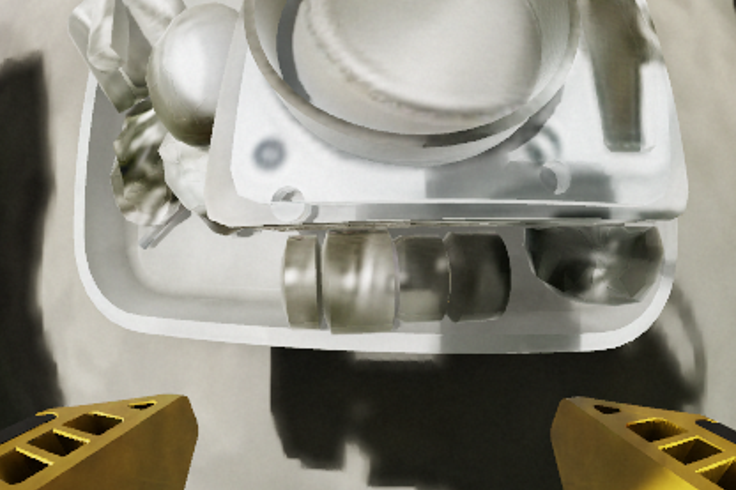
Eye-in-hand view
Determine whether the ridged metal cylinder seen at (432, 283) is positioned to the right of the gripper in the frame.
Yes
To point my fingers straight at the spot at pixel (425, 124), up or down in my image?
Up
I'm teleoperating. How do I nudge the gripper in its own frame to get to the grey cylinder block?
Right 0.9cm, up 7.9cm, forward 2.8cm
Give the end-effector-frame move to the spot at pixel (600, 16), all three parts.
Right 7.0cm, up 10.5cm, forward 4.4cm
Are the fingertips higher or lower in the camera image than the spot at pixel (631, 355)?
Lower
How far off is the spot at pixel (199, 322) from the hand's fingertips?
Approx. 8.6cm
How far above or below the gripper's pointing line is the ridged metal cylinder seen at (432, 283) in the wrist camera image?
Up 1.5cm
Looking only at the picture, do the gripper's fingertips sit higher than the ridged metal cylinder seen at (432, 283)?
No
